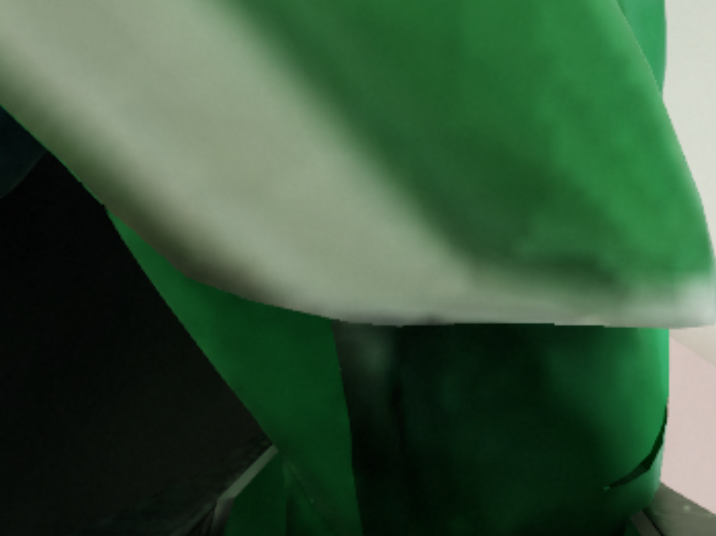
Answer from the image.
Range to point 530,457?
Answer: Approximately 7.9 cm.
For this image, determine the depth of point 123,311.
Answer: Approximately 19.2 cm.
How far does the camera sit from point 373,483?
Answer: Approximately 7.1 cm.
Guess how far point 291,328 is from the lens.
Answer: Approximately 6.2 cm.
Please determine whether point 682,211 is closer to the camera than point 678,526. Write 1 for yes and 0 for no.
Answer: 1
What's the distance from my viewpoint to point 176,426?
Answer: Approximately 18.4 cm.
